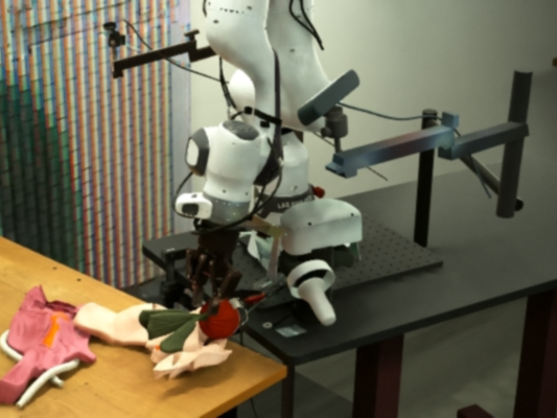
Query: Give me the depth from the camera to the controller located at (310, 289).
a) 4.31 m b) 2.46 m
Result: b
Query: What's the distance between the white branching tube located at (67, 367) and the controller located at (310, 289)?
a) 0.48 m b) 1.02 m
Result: a
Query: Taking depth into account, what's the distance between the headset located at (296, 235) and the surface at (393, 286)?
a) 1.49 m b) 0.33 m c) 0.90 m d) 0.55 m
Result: b
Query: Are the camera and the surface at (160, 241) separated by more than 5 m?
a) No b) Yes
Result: a
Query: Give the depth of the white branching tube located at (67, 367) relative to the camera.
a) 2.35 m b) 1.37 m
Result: a
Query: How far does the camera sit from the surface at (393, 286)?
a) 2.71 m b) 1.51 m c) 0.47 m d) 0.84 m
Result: a
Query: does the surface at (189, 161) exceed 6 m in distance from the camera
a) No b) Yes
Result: a
